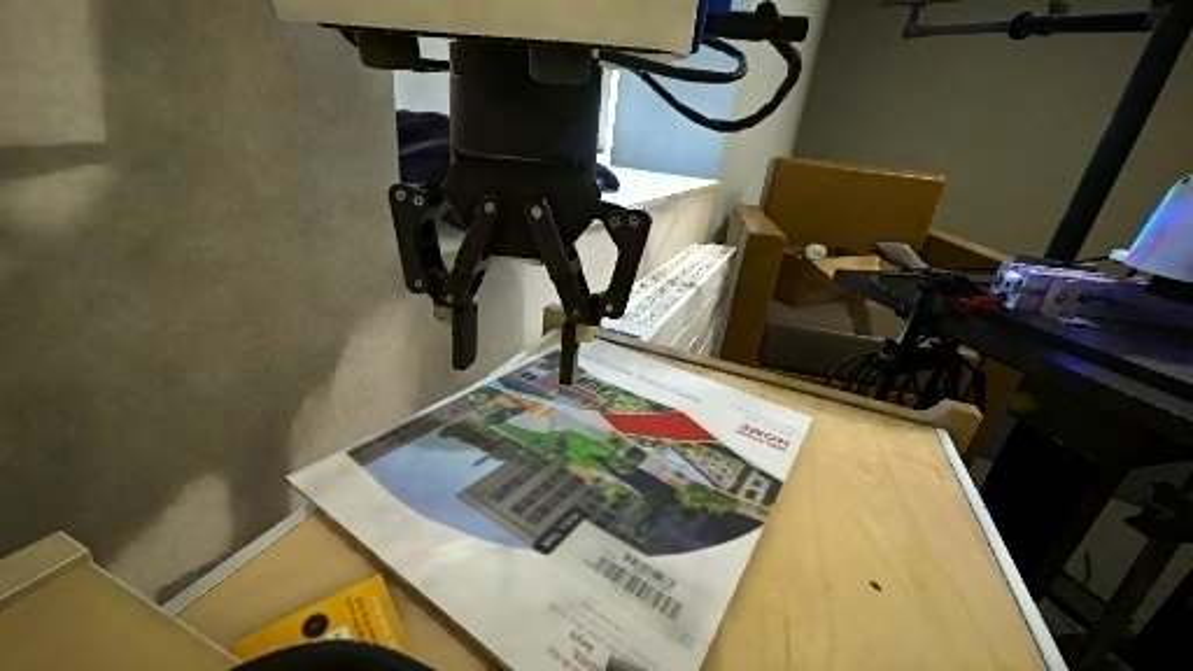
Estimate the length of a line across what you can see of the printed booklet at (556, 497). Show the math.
Physical span: about 22.0 cm
Endpoints: (391, 424), (738, 578)
Span in pixels = sqrt((738 - 391)^2 + (578 - 424)^2) = 380 px
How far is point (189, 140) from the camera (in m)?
0.245
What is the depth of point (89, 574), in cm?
16.1
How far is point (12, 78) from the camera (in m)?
0.188
